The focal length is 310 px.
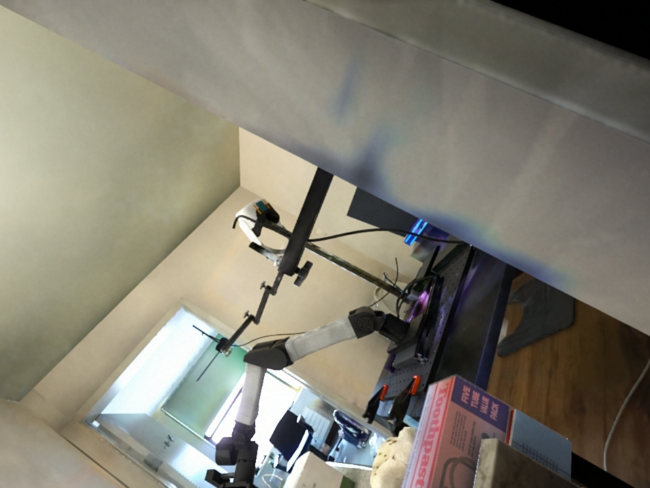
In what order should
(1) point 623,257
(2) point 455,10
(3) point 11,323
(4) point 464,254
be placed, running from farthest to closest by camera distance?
(3) point 11,323
(4) point 464,254
(1) point 623,257
(2) point 455,10

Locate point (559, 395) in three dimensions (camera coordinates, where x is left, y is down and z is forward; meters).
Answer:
(-1.029, 0.669, 1.448)

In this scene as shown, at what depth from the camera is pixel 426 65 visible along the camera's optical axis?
0.758 ft

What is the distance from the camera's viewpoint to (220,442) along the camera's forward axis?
904mm

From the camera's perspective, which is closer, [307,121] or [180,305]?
[307,121]

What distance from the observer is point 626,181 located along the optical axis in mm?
229

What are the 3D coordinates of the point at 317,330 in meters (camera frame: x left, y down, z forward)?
(0.026, 0.238, 0.859)

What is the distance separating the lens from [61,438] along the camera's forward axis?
1.73m

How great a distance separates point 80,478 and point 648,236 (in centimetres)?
216.1

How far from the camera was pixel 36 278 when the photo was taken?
1.51 meters

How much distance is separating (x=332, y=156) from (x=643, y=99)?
8.80 inches

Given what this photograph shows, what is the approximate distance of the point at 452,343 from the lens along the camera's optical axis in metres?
0.67

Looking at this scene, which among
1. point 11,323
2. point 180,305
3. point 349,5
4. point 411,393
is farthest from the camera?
point 180,305

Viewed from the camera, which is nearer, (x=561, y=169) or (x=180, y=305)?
(x=561, y=169)

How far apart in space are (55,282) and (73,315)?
36.1 cm

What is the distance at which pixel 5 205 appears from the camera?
1211 millimetres

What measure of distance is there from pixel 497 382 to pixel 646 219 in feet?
6.59

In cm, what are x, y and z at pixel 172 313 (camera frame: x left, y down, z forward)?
(115.9, 52.2, 227.5)

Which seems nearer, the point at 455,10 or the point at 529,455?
the point at 455,10

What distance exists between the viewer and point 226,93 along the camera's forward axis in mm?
330

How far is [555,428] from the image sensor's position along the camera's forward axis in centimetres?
137.6

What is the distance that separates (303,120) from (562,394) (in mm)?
1732

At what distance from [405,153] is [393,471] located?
0.36 meters
